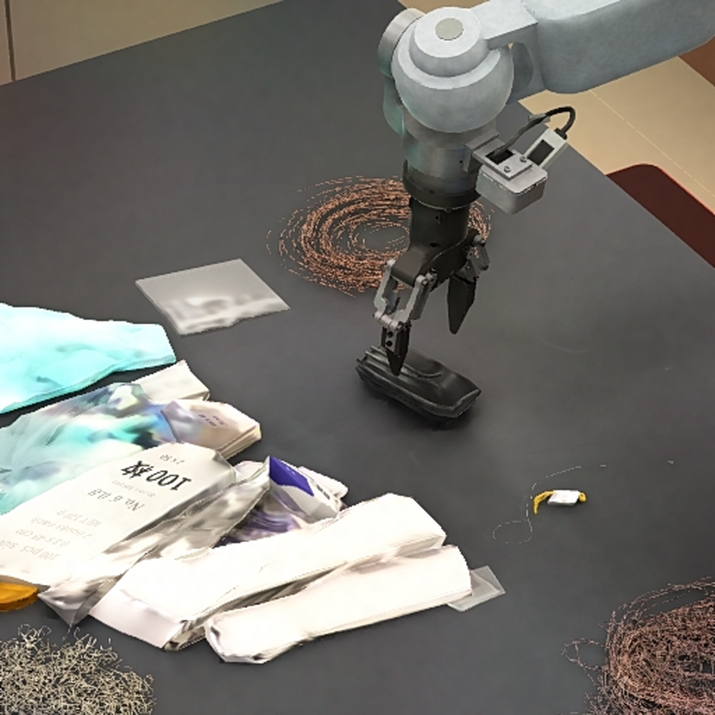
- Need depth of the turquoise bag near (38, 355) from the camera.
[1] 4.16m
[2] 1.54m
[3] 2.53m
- 3
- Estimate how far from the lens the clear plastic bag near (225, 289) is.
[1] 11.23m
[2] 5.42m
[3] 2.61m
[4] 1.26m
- 3
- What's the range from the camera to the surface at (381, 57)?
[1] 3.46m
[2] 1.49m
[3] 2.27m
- 3
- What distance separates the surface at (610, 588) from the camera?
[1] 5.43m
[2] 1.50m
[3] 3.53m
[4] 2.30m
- 4
